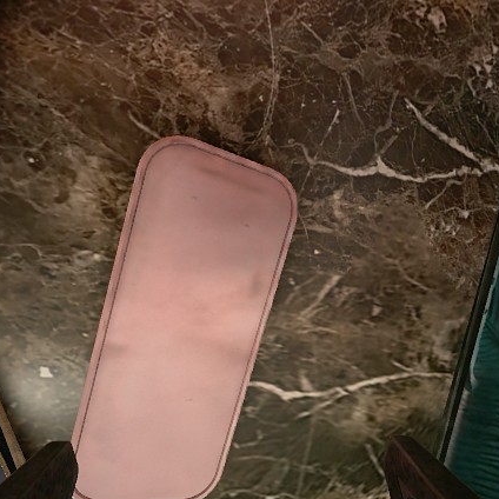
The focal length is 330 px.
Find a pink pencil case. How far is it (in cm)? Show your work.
Pixel: (197, 353)
Endpoints: (102, 312), (257, 350)
Apparent size = sqrt((257 - 102)^2 + (350 - 312)^2) = 160 px
Real size ≈ 8.8 cm
Depth = focal length * real size / apparent size = 330 * 8.8 / 160 = 18.2 cm
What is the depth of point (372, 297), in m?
0.248
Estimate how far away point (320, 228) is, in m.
0.224
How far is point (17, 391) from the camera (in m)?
0.183
